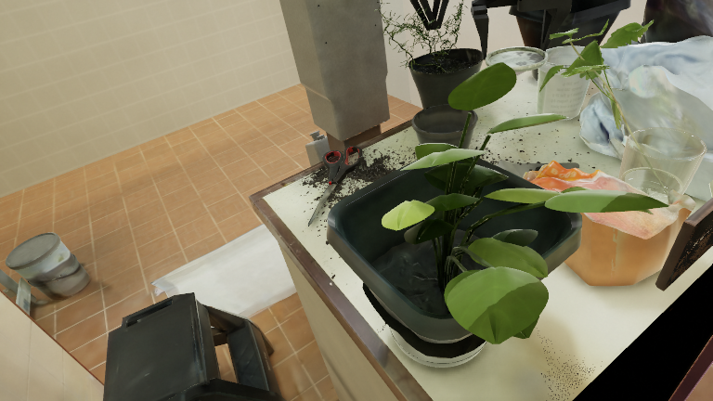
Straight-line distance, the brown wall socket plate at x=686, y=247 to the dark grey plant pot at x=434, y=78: 0.471 m.
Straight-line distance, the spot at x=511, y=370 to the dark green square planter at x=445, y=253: 0.141 m.
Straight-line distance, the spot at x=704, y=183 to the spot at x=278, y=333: 1.403 m.
